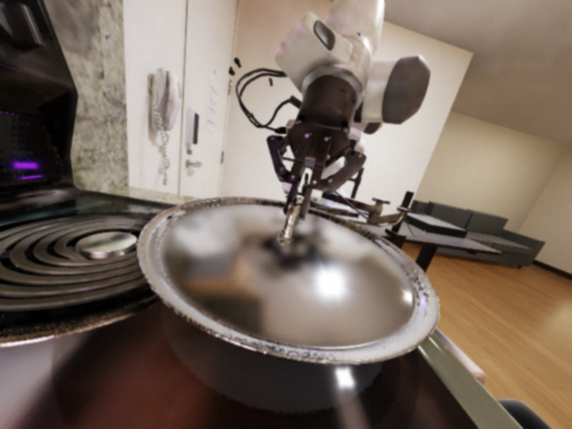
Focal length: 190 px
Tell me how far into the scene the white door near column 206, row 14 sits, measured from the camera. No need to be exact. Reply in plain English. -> Maybe 40 inches.
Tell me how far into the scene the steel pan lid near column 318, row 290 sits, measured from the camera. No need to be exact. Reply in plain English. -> Maybe 6 inches.
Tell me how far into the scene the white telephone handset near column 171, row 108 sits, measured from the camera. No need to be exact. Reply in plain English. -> Maybe 27 inches.
